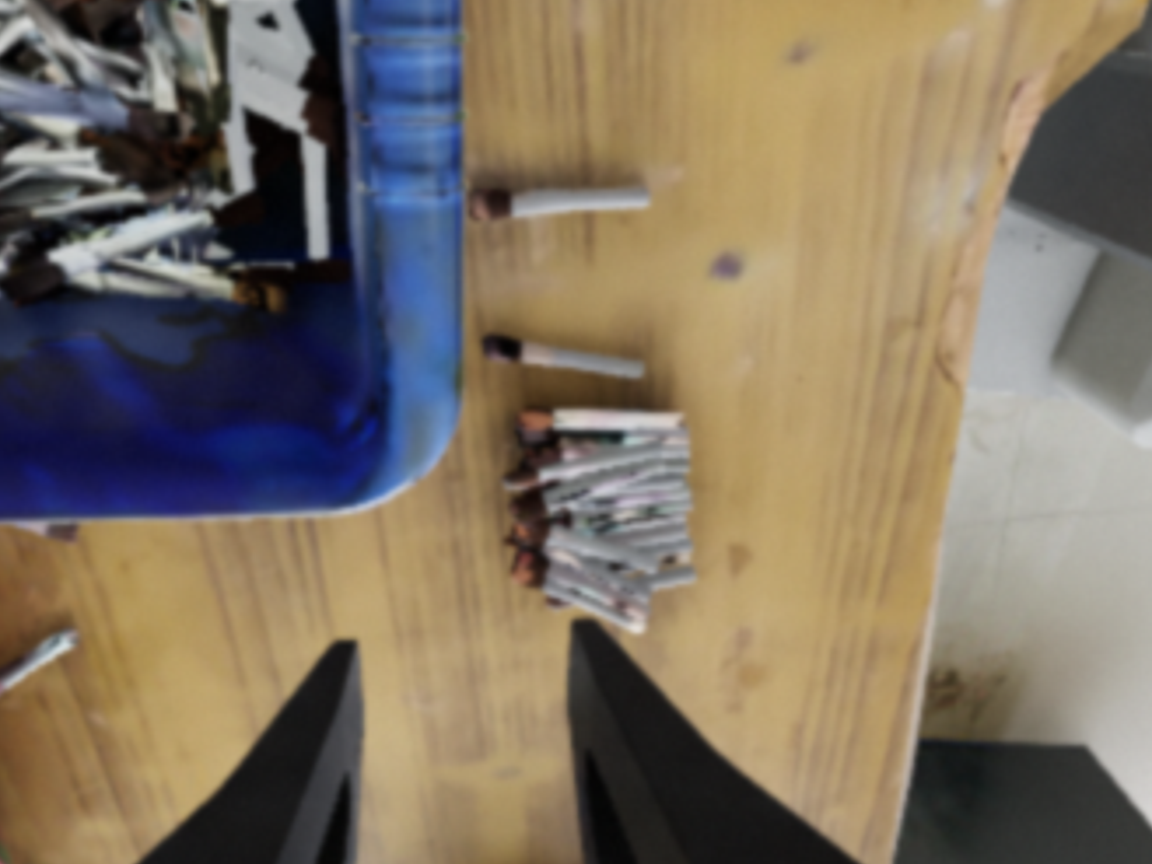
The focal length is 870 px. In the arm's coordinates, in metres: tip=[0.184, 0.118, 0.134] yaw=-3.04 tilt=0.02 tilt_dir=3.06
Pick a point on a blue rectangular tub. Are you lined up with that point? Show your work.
Blue rectangular tub: at (229, 445)
Where the gripper would land: (449, 360)
Gap right in the image ≈ -0.031 m
Gap up in the image ≈ 0.020 m (as if seen from straight overhead; perspective puts the point's pixel below the landing spot)
Image right, in the arm's axes = (cos(yaw), sin(yaw)) = (cos(-3.04), sin(-3.04)) = (-0.995, -0.101)
Image up, in the arm's axes = (-sin(yaw), cos(yaw)) = (0.101, -0.995)
Move = gap right × image right + gap up × image up = -0.031 × (-0.995, -0.101) + 0.020 × (0.101, -0.995) = (0.033, -0.017) m
Target = tip + move = (0.184, 0.118) + (0.033, -0.017) = (0.217, 0.101) m
Length of the move = √(0.033² + (-0.017)²) = 0.037 m
Lined up (within 0.02 m)? 0.037 ≥ 0.02, so no
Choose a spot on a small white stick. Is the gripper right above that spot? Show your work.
Small white stick: at (509, 355)
Where the gripper would land: (449, 360)
Gap right in the image ≈ 0.013 m
Gap up in the image ≈ 0.003 m
Image right, in the arm's axes = (cos(yaw), sin(yaw)) = (cos(-3.04), sin(-3.04)) = (-0.995, -0.101)
Image up, in the arm's axes = (-sin(yaw), cos(yaw)) = (0.101, -0.995)
Move = gap right × image right + gap up × image up = 0.013 × (-0.995, -0.101) + 0.003 × (0.101, -0.995) = (-0.013, -0.004) m
Target = tip + move = (0.184, 0.118) + (-0.013, -0.004) = (0.171, 0.114) m
Length of the move = √((-0.013)² + (-0.004)²) = 0.014 m
Lined up (within 0.02 m)? 0.014 < 0.02, so yes
